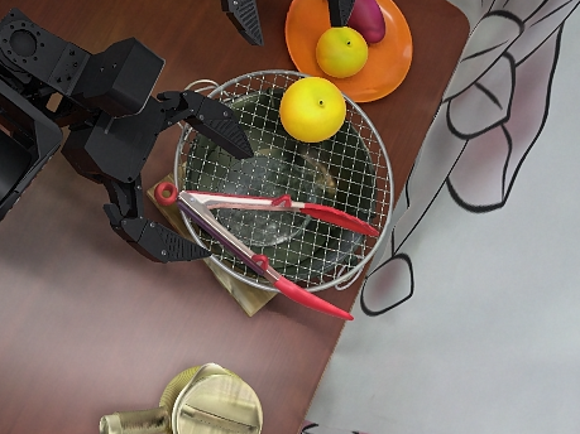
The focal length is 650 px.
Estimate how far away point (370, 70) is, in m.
0.991
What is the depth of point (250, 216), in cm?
82.0
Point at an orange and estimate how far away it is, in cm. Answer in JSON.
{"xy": [321, 114], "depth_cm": 70.4}
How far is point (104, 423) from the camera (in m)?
0.735
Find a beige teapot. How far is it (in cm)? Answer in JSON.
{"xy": [153, 422], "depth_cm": 74.0}
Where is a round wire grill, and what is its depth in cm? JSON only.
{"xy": [372, 128], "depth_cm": 77.8}
